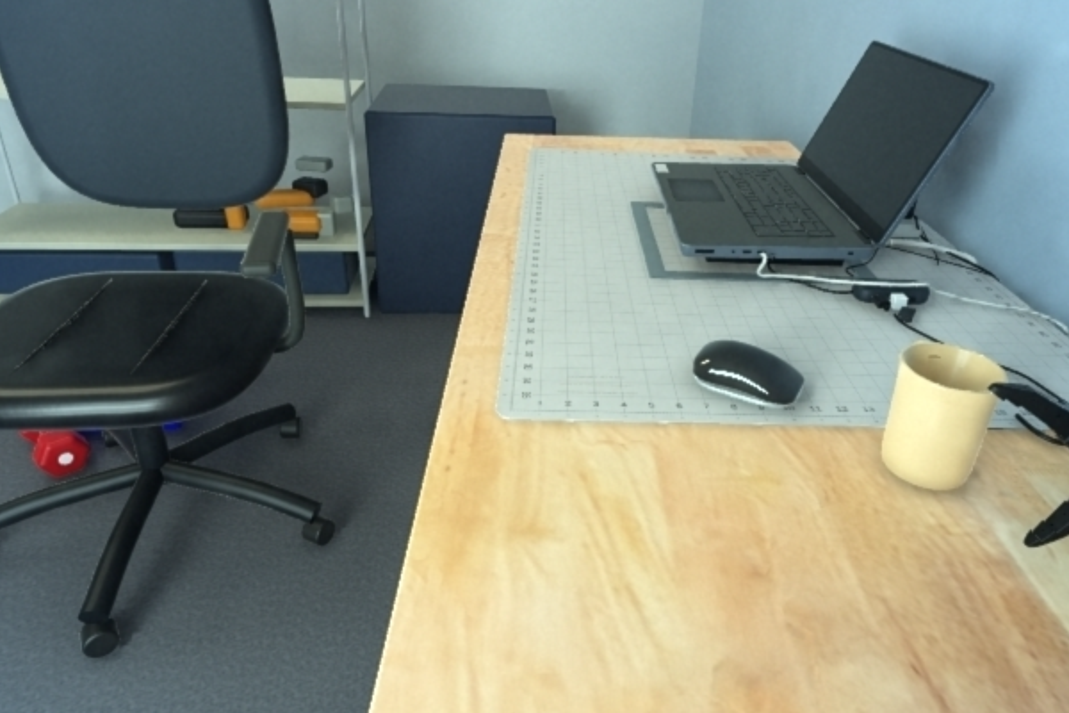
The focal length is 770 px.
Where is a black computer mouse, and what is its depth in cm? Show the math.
Position in the image: (711, 369)
Edges: (695, 356), (801, 388)
Size in the image = sqrt((801 - 695)**2 + (388 - 356)**2) = 111 px
Real size ~ 10.2 cm
Depth = focal length * real size / size in the image = 770 * 10.2 / 111 = 70.8 cm
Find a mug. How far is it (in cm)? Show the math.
Position in the image: (941, 396)
Edges: (908, 480), (962, 347)
Size in the image = sqrt((962 - 908)**2 + (480 - 347)**2) = 144 px
Real size ~ 11.8 cm
Depth = focal length * real size / size in the image = 770 * 11.8 / 144 = 63.1 cm
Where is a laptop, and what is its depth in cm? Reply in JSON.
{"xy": [884, 164], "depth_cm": 102.8}
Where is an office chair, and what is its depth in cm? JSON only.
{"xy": [106, 84], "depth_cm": 146.3}
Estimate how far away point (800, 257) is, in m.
0.969
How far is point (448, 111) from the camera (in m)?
2.226
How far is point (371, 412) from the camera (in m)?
1.963
